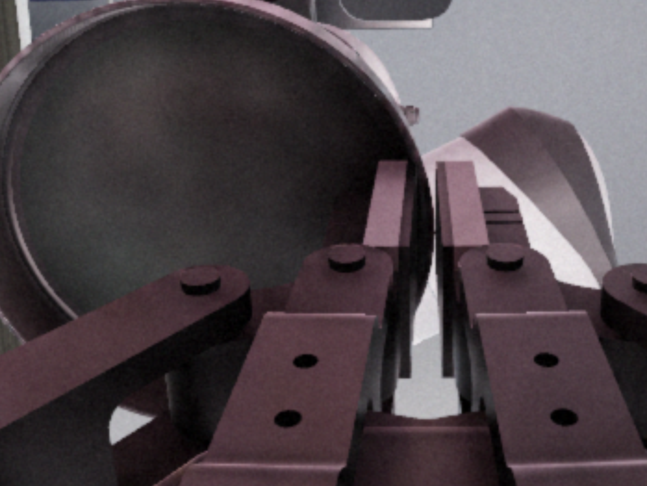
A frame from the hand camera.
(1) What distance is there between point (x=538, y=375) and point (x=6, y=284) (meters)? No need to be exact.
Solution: 0.12 m
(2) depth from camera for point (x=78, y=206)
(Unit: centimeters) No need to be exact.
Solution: 17 cm
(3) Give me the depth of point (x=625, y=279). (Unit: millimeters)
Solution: 110 mm
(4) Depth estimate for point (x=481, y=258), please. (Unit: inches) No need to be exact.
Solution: 5 in
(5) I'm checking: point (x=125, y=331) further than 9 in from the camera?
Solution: nope
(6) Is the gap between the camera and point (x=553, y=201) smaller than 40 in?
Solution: yep
